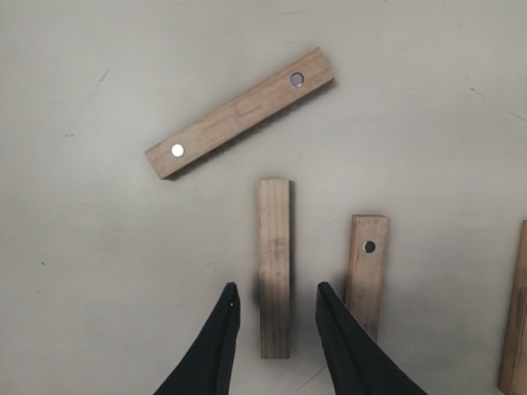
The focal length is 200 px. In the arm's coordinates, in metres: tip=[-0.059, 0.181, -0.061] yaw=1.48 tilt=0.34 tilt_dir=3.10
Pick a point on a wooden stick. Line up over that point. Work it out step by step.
Wooden stick: pixel (298, 75)
Spot straight below the gripper: (277, 284)
Gap right in the picture ≈ 0.011 m
Gap up in the picture ≈ 0.115 m
Picture right, in the arm's axes = (cos(yaw), sin(yaw)) = (cos(1.48), sin(1.48)) = (0.091, 0.996)
Picture up, in the arm's axes = (-sin(yaw), cos(yaw)) = (-0.996, 0.091)
Move = gap right · picture right + gap up · picture up = 0.011 · (0.091, 0.996) + 0.115 · (-0.996, 0.091) = (-0.114, 0.021) m
New position = tip + move = (-0.059, 0.181) + (-0.114, 0.021) = (-0.173, 0.202) m
Length of the move = √((-0.114)² + 0.021²) = 0.116 m
Lined up to begin with (within 0.02 m)? 0.116 ≥ 0.02, so no
